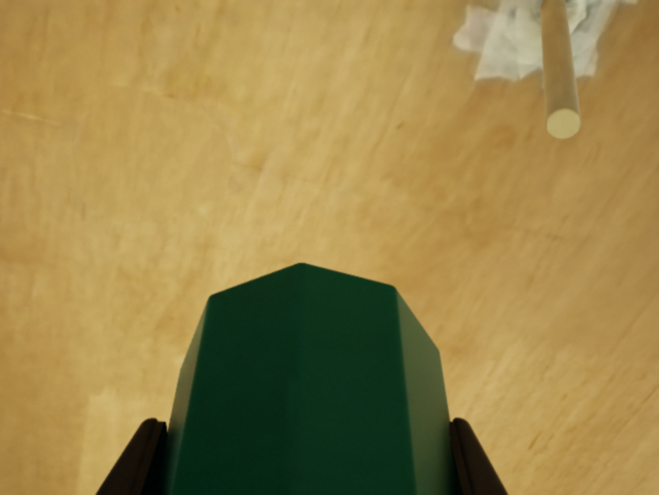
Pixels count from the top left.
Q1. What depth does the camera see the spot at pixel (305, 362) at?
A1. 8.4 centimetres.

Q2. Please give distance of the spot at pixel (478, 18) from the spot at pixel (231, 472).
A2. 16.5 centimetres.

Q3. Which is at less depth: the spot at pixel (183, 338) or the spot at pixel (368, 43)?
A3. The spot at pixel (368, 43).

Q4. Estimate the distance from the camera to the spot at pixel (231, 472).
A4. 7.6 centimetres.

